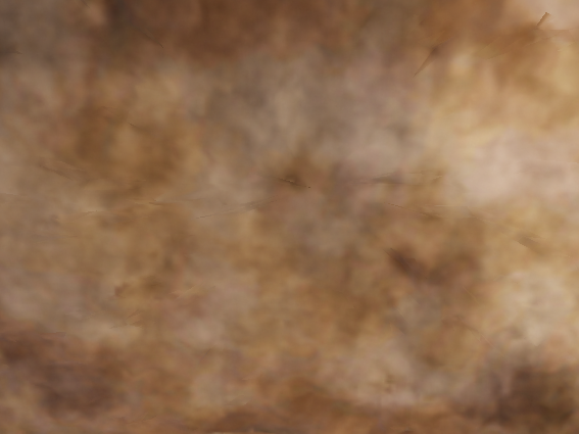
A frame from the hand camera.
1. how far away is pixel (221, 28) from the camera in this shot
The distance between the lens and pixel (221, 28) is 0.079 m.
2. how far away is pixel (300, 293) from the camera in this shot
The distance between the lens and pixel (300, 293) is 0.092 m.
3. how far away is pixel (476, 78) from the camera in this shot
The distance between the lens and pixel (476, 78) is 0.081 m.
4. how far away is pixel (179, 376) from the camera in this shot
The distance between the lens and pixel (179, 376) is 0.098 m.
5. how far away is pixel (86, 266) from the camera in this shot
The distance between the lens and pixel (86, 266) is 0.092 m.
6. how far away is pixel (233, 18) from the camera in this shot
The distance between the lens and pixel (233, 18) is 0.079 m.
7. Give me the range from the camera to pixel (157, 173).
From the lens, pixel (157, 173) is about 0.087 m away.
